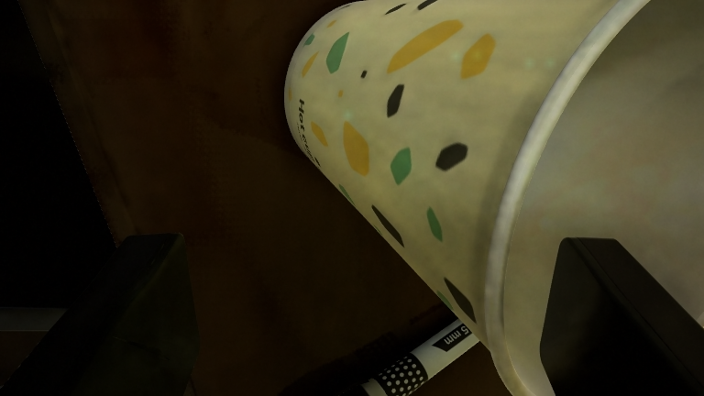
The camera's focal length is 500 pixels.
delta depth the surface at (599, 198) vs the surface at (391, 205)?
3.7 cm.
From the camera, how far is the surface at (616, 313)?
5.3 cm.
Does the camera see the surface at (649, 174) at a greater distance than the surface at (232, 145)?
No.
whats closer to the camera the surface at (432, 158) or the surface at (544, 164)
The surface at (432, 158).
